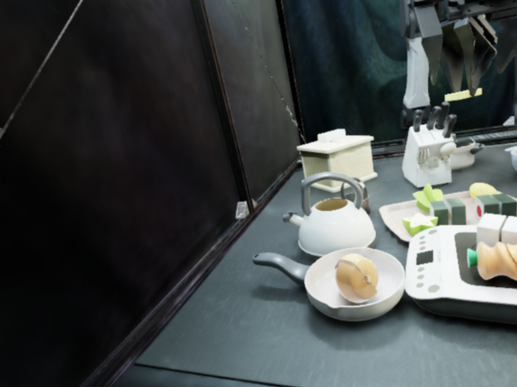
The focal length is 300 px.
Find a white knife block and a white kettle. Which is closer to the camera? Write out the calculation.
White knife block: pixel (411, 168), depth ≈ 67.2 cm
White kettle: pixel (352, 224), depth ≈ 43.6 cm
Depths: 43.6 < 67.2
Closer to the camera: white kettle
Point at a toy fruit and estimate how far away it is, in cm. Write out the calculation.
Pixel: (345, 278)
Edges: (334, 273), (373, 296)
Size in pixels = sqrt((373 - 334)^2 + (296 - 273)^2) = 45 px
Real size ≈ 5.0 cm
Depth = focal length * real size / size in pixels = 300 * 5.0 / 45 = 33.3 cm
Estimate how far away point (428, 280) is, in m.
0.322
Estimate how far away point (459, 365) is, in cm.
25.5
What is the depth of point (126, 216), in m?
0.361
